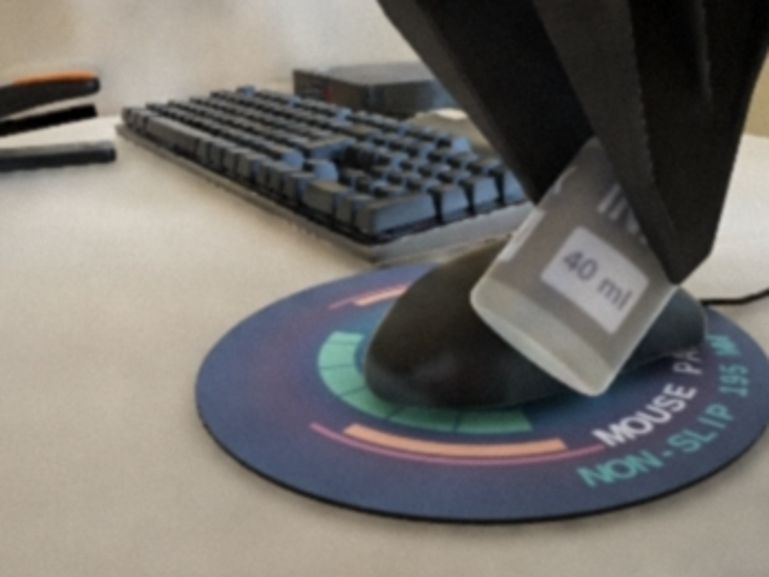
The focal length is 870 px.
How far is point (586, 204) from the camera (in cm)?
18.5
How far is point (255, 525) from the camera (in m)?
0.212
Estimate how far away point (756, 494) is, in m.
0.222
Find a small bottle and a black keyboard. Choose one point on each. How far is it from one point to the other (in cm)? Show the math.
Small bottle: pixel (584, 330), depth: about 17.6 cm
Black keyboard: pixel (312, 177), depth: about 46.9 cm
Difference across the image: about 11.1 cm
Depth difference = 46.9 - 17.6 = 29.3 cm
Straight-line distance = sqrt(difference across the image^2 + depth difference^2) = sqrt(11.1^2 + 29.3^2) = 31.3 cm
